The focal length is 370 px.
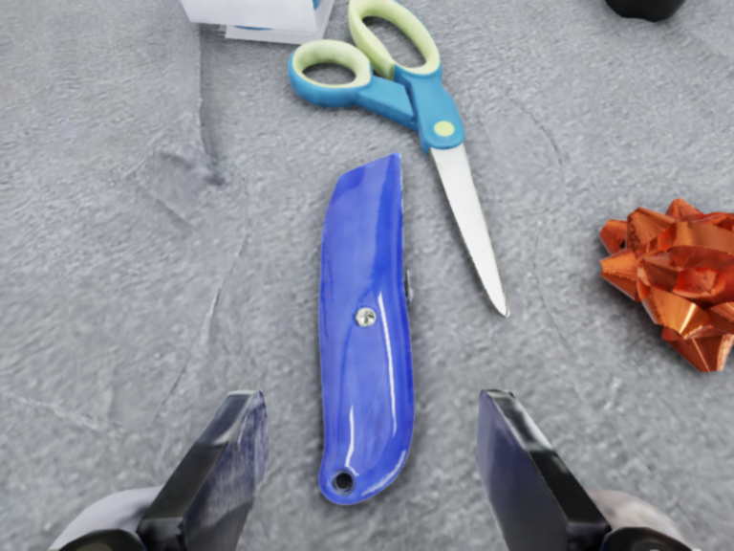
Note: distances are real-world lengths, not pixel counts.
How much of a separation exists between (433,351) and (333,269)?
0.166ft

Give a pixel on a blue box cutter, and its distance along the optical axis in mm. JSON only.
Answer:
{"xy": [381, 370], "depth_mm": 127}

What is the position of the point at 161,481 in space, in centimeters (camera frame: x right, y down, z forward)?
(-6.7, 6.7, 12.1)

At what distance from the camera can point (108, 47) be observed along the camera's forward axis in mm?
228

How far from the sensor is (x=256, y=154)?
0.185 meters

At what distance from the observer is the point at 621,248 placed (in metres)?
0.161

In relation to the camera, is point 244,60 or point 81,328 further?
point 244,60

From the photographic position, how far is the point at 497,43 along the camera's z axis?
0.734 feet

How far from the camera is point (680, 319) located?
126mm

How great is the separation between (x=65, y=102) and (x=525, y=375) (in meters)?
0.269

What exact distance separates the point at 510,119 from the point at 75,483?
0.796 feet

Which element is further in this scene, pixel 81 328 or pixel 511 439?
pixel 81 328

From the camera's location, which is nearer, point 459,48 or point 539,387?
point 539,387

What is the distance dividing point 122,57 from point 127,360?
0.188 metres

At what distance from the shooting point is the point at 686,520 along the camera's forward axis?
0.390 ft

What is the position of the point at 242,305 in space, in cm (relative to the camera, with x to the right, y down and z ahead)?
(-5.0, 1.2, 15.0)

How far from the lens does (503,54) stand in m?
0.220

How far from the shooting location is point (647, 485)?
0.406 ft

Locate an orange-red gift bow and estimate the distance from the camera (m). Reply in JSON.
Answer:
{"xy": [687, 253], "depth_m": 0.149}
